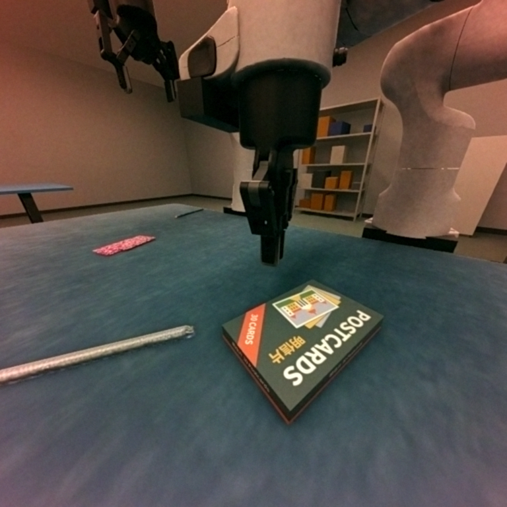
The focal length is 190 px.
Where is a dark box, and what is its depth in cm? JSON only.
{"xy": [290, 348], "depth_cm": 16.8}
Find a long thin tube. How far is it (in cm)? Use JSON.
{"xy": [82, 357], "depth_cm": 17.4}
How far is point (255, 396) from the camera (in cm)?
14.9
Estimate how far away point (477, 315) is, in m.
0.227
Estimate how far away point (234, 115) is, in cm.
20.9
